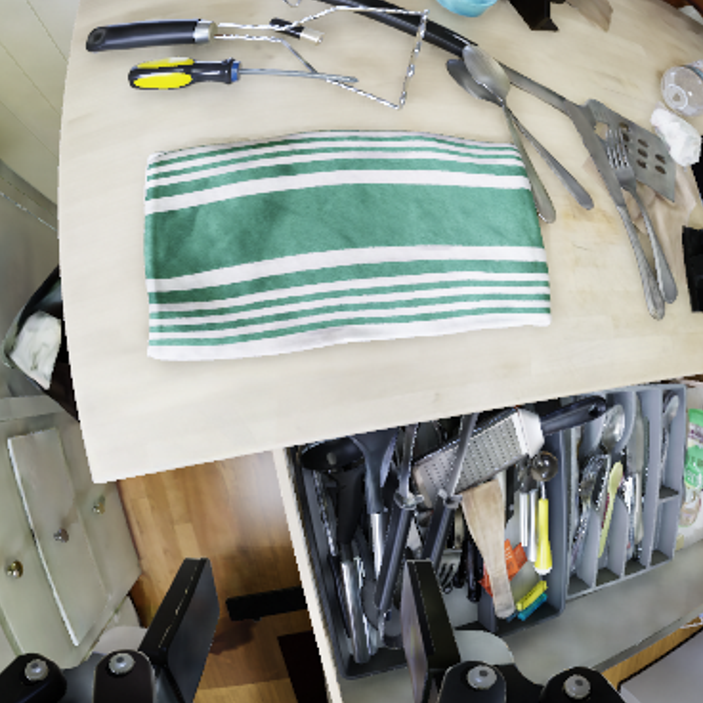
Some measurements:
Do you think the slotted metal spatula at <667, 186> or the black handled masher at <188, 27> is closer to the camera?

black handled masher

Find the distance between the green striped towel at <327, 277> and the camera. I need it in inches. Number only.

12.5

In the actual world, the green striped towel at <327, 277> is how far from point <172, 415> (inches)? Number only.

6.0

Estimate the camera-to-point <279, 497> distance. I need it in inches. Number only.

46.7

